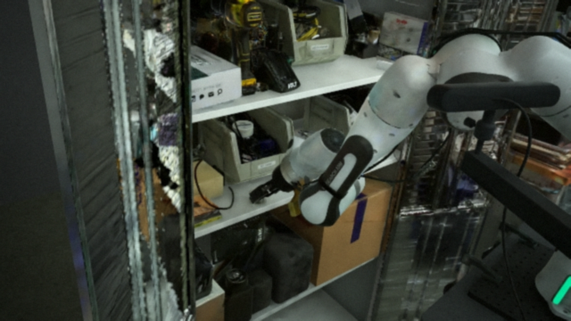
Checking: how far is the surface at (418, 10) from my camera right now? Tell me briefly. Maybe 150 cm.
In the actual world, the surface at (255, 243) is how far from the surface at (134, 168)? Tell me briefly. Straight line: 79 cm.
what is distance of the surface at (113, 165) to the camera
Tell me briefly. I'd estimate 71 cm.
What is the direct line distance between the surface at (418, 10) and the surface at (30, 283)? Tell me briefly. It's about 224 cm.
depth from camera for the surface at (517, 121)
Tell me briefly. That's 168 cm.
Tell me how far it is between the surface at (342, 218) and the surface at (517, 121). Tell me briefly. ~71 cm
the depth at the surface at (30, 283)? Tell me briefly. The camera is 243 cm from the surface at (30, 283).
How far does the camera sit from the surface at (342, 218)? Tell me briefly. Roughly 159 cm.
